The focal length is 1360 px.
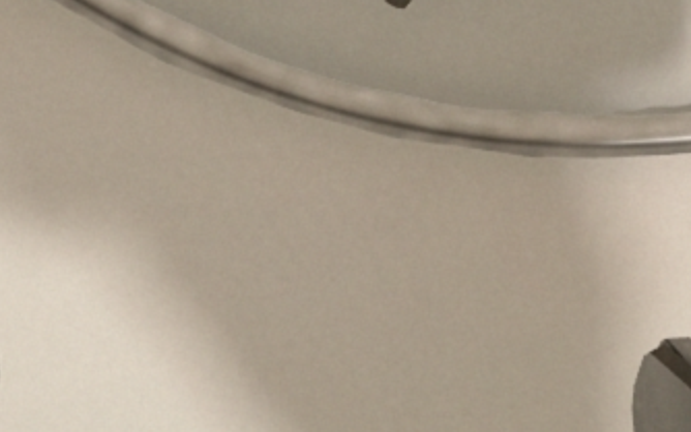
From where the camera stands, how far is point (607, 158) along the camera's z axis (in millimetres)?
276

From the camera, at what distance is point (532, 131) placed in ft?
0.894

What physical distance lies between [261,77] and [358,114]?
2.1 centimetres

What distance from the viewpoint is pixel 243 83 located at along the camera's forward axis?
263 mm

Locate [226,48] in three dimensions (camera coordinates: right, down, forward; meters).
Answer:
(-0.023, -0.033, 0.263)

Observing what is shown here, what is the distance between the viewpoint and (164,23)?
258 millimetres

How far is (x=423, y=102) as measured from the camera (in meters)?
0.273

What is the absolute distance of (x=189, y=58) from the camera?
0.850 feet

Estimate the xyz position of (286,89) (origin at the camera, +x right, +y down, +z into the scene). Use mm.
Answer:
(-11, -25, 264)

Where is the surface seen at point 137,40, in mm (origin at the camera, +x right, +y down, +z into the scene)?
(-39, -33, 256)

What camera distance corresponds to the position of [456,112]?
27.3 centimetres

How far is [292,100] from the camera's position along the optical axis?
0.265 m

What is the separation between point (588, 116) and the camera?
0.907ft
